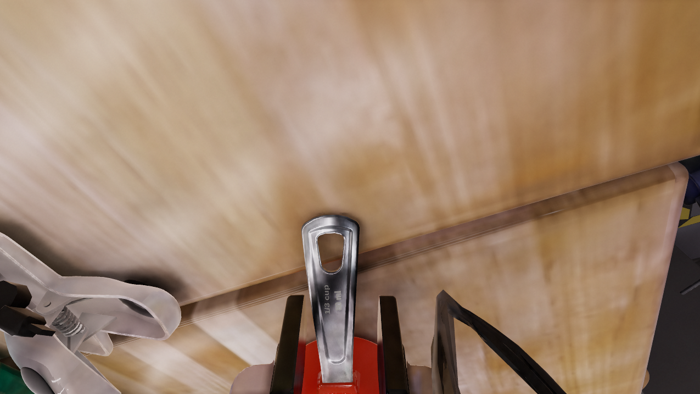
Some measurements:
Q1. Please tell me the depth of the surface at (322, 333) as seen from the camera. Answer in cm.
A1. 11.8 cm.

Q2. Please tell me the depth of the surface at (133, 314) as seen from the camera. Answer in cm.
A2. 14.0 cm.

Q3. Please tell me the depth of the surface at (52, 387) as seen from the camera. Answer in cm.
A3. 9.5 cm.

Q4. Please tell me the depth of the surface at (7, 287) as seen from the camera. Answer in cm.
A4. 6.6 cm.

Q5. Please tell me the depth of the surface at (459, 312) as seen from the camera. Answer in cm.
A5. 8.9 cm.

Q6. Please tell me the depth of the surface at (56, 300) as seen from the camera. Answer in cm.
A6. 11.9 cm.

